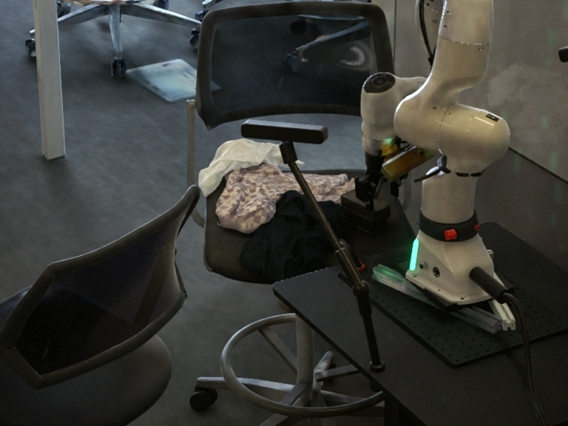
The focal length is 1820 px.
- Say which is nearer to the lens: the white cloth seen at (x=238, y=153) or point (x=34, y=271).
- That's the white cloth seen at (x=238, y=153).
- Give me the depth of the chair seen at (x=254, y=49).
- It's roughly 447cm from the lens.
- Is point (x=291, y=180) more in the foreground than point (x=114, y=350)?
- No.
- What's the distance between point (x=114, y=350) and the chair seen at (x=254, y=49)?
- 122cm or so.
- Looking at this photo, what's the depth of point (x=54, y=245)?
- 575cm, roughly.
